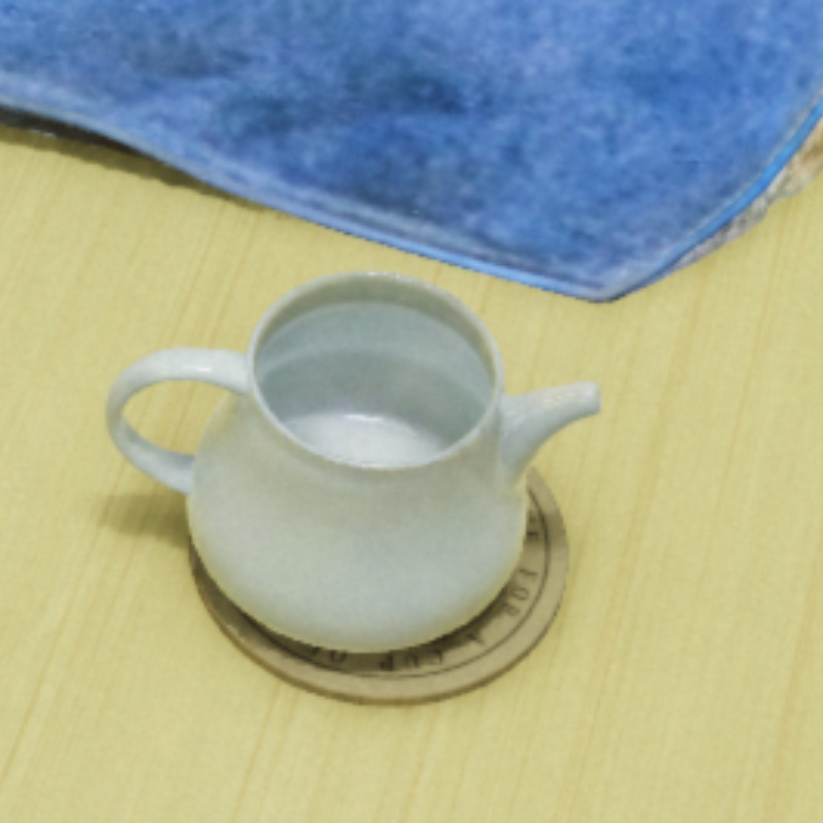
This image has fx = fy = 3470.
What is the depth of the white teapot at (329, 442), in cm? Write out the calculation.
True span ≈ 10.1 cm
Edge pixels: (175, 349), (519, 557)
Apparent span = √((519 - 175)² + (557 - 349)²) = 402 px
Depth = focal length · true span / apparent span = 3470 · 10.1 / 402 = 87.2 cm
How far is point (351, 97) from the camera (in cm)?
98.7
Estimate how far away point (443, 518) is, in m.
0.830
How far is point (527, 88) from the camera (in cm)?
98.8
